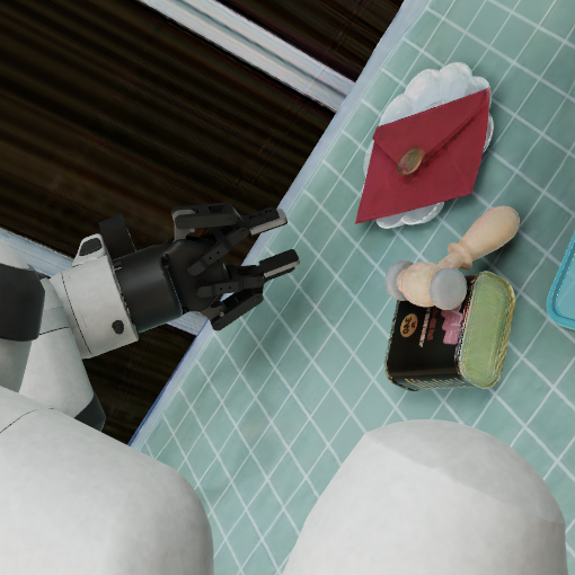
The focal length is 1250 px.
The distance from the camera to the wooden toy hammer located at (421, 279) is 3.4 feet.
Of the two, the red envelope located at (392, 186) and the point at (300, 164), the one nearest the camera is the red envelope located at (392, 186).
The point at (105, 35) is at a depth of 5.5 feet.
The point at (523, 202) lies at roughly 3.6 feet from the camera.
